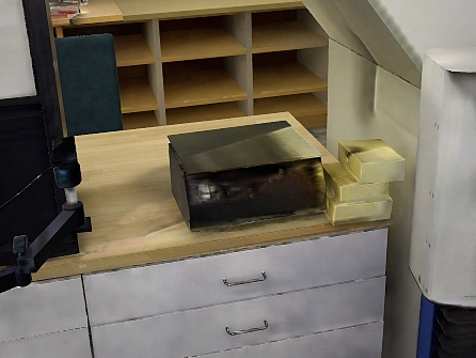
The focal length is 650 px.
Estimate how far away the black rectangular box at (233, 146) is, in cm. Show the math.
Physical span ≈ 33.7 cm
Opposite edges: (177, 155), (304, 137)
Span in the image = sqrt((304 - 177)^2 + (155 - 137)^2) = 128 px
Distance from the camera = focal length * physical span / span in the image = 650 * 33.7 / 128 = 171.1 cm
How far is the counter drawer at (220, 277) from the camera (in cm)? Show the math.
Physical span ≈ 76.7 cm
Opposite edges: (86, 299), (386, 252)
Span in the image = sqrt((386 - 86)^2 + (299 - 252)^2) = 304 px
Distance from the camera = focal length * physical span / span in the image = 650 * 76.7 / 304 = 164.0 cm
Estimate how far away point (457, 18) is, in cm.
154.1
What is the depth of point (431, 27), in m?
1.533
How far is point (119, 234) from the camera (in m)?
1.618
